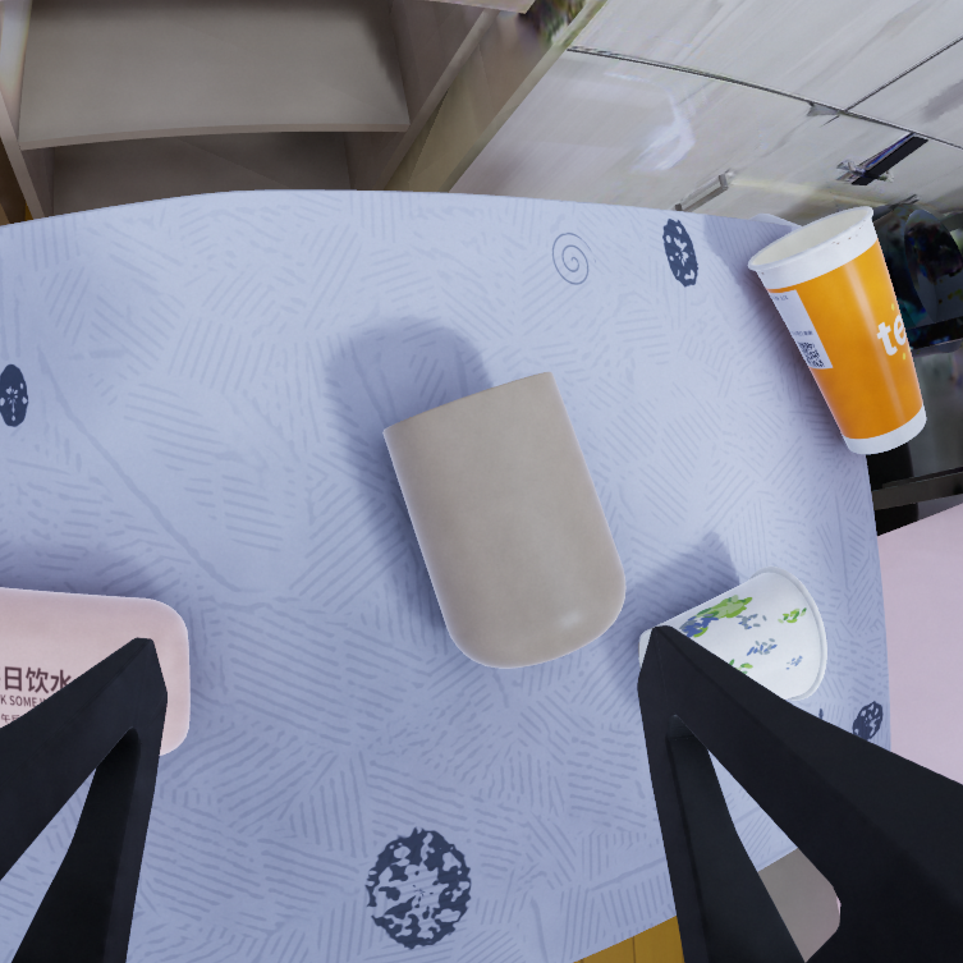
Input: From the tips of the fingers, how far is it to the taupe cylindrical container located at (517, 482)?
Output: The gap is 0.157 m.
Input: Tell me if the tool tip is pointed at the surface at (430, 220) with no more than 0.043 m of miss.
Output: Yep.
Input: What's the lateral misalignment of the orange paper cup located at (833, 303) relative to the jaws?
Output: Roughly 0.239 m to the right.
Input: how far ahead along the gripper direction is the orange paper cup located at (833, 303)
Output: Approximately 0.268 m.
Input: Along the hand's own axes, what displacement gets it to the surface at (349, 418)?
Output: The TCP reaches the surface at (349, 418) after a tool-frame translation of 0.025 m to the left, 0.055 m down and 0.209 m forward.
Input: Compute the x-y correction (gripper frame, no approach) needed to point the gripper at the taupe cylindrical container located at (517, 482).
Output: The gripper should go 0.040 m to the right and 0.050 m down.
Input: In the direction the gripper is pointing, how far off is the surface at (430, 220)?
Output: 0.276 m along the approach axis.
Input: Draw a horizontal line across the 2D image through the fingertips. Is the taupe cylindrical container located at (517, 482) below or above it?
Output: The taupe cylindrical container located at (517, 482) appears above the fingertips in the 2D image.
